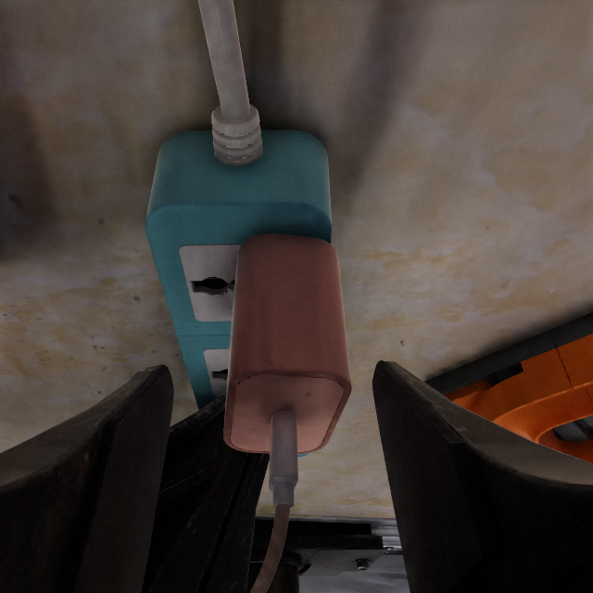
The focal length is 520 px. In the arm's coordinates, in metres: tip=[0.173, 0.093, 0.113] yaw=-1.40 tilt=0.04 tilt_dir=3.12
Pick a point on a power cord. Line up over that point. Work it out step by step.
Power cord: at (224, 69)
Where the gripper would land: (273, 302)
Gap right in the picture ≈ -0.009 m
Gap up in the picture ≈ 0.064 m
Picture right, in the arm's axes = (cos(yaw), sin(yaw)) = (cos(-1.40), sin(-1.40)) = (0.170, -0.985)
Picture up, in the arm's axes = (-sin(yaw), cos(yaw)) = (0.985, 0.170)
Move = gap right · picture right + gap up · picture up = -0.009 · (0.170, -0.985) + 0.064 · (0.985, 0.170) = (0.062, 0.020) m
Goal = tip + move = (0.173, 0.093) + (0.062, 0.020) = (0.235, 0.113) m
Distance to move = √(0.062² + 0.020²) = 0.065 m
Already lined up (within 0.02 m)? 0.065 ≥ 0.02, so no
